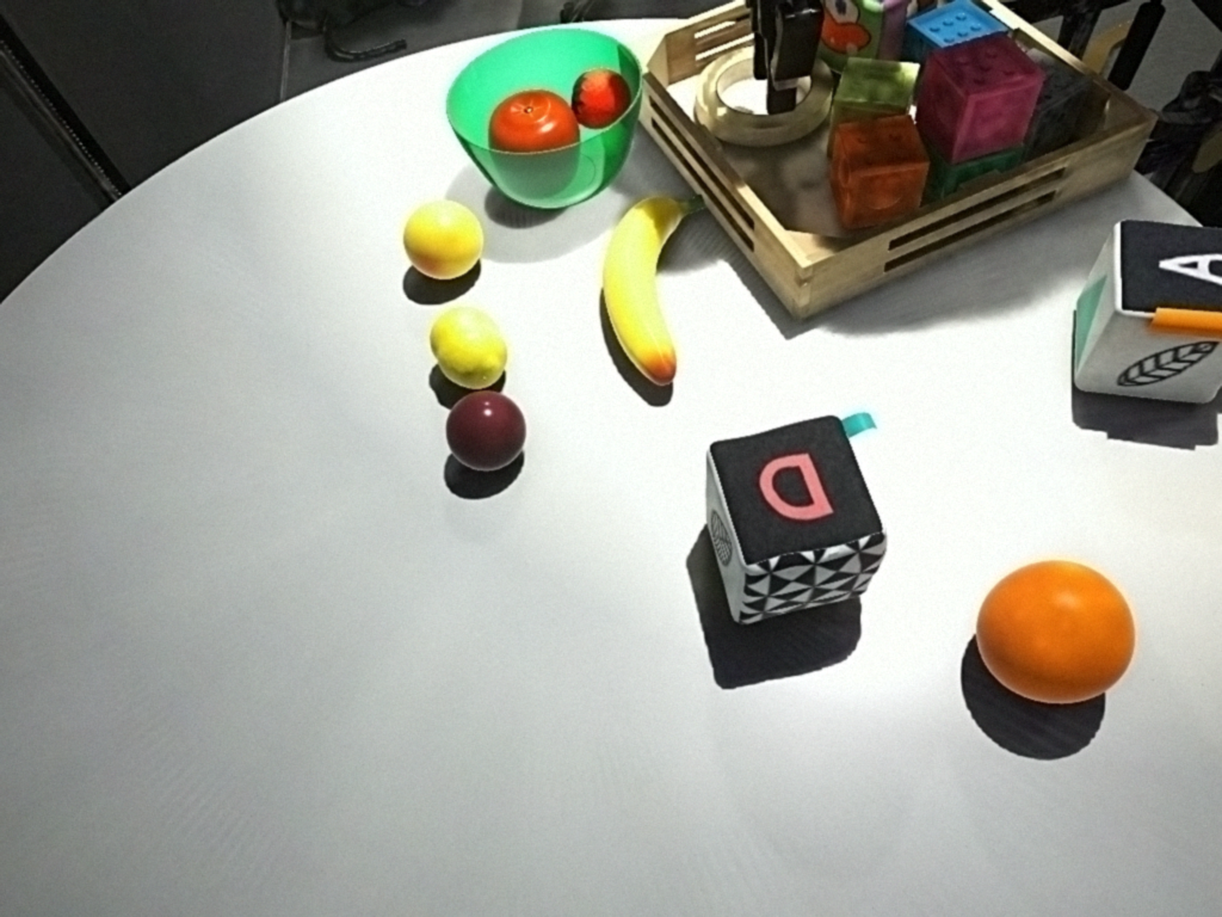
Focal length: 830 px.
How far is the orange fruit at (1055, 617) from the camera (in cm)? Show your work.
Actual size ≈ 6.8 cm
Endpoints: (1055, 560), (1055, 703)
Size in the image = 703 - 560 = 143 px
Distance from the camera = focal length * actual size / size in the image = 830 * 6.8 / 143 = 39.5 cm
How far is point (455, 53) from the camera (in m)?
0.813
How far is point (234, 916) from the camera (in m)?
0.423
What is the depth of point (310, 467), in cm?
56.8
